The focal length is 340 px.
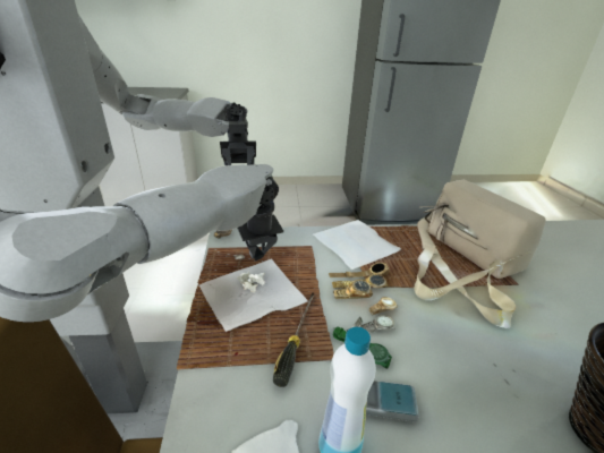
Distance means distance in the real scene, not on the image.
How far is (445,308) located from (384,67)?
1864 millimetres

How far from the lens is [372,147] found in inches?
98.36

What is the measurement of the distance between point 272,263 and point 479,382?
21.71 inches

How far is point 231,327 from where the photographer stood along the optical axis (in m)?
0.737

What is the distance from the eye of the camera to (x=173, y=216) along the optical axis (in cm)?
49.9

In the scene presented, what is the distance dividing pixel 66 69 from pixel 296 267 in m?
0.678

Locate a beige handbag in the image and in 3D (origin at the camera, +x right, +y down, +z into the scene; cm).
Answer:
(478, 223), at (48.8, -0.8, 95.0)

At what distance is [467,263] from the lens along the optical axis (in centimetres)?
99.9

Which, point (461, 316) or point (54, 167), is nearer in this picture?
point (54, 167)

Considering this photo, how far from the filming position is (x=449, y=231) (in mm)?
1039

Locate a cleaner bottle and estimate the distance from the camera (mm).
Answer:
[350,403], 448 mm

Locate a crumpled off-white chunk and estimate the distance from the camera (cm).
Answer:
(258,279), 86.5 cm

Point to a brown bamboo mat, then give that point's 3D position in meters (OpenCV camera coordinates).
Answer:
(213, 343), at (-0.186, 0.246, 0.716)

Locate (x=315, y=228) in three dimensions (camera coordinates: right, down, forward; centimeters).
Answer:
(4.6, 0.6, 114.2)

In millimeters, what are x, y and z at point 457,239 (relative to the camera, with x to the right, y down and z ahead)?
(460, 38, 1018)

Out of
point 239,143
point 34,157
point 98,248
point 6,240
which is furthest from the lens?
point 239,143

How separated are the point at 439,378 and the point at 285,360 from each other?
0.304m

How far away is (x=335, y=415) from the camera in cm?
47.1

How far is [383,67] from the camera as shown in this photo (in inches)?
87.59

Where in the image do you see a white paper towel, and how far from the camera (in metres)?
(243, 305), 0.810 metres

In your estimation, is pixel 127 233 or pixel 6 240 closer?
pixel 6 240

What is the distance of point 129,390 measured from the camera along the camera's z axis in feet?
3.742
